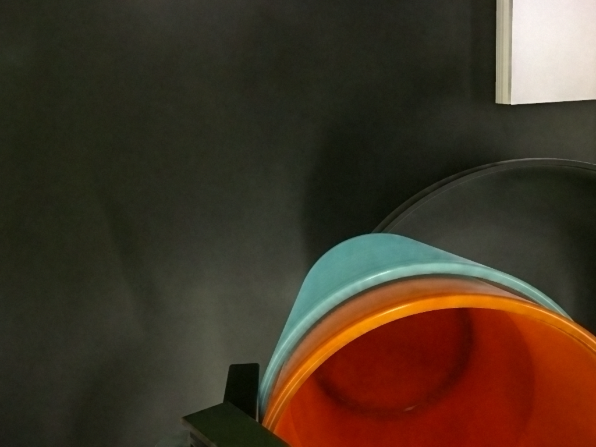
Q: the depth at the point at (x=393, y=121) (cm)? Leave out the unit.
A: 30.6
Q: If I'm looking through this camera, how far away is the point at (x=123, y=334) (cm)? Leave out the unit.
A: 32.1
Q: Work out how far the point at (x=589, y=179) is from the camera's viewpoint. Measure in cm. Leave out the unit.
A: 27.3
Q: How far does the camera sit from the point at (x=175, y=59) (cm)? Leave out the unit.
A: 29.5
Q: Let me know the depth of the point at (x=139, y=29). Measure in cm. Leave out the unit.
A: 29.1
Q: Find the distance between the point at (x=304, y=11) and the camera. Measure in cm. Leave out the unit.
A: 29.4
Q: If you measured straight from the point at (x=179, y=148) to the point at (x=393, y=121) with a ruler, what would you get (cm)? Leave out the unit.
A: 9.9
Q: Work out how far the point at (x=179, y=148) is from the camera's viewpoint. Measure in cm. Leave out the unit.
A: 30.3
